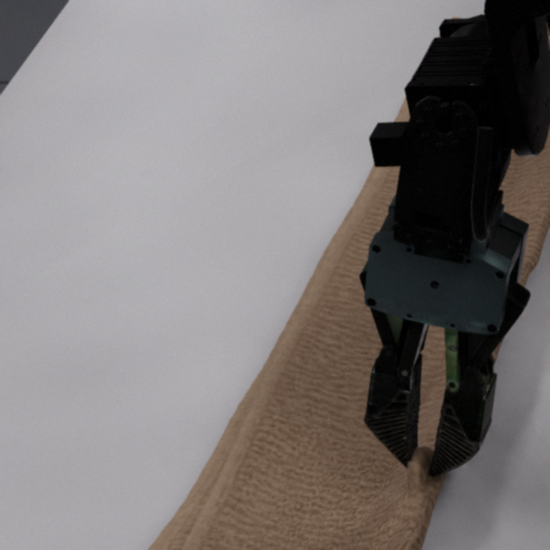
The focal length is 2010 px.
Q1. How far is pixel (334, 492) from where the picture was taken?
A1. about 4 feet

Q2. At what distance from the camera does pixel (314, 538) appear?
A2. about 4 feet

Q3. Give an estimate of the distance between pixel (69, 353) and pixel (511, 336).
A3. about 1 foot

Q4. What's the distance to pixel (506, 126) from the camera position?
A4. about 3 feet

